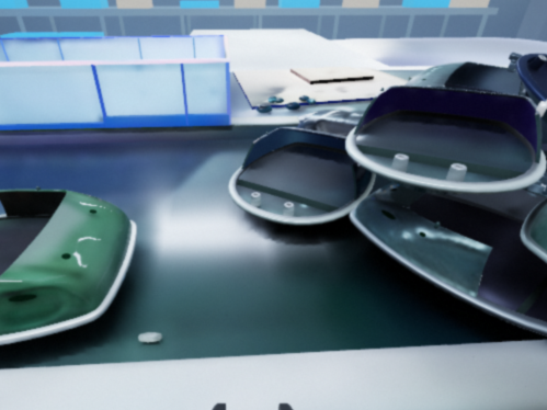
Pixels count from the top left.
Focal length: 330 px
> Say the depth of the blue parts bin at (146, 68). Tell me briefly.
Looks like 47.4cm.
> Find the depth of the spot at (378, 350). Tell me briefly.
Roughly 19.8cm from the viewpoint.
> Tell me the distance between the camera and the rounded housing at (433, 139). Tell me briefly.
Close to 29.9cm.
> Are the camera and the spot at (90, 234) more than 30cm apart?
Nope
